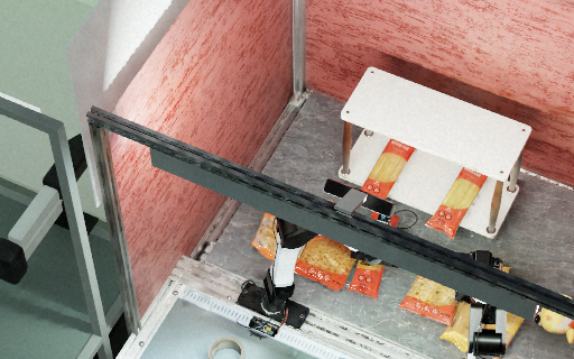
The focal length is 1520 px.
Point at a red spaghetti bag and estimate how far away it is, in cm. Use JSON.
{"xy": [456, 195], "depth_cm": 439.5}
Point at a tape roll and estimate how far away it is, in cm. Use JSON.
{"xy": [218, 346], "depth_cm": 418.1}
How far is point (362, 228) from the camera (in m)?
3.289
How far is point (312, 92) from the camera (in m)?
4.749
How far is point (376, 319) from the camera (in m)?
4.265
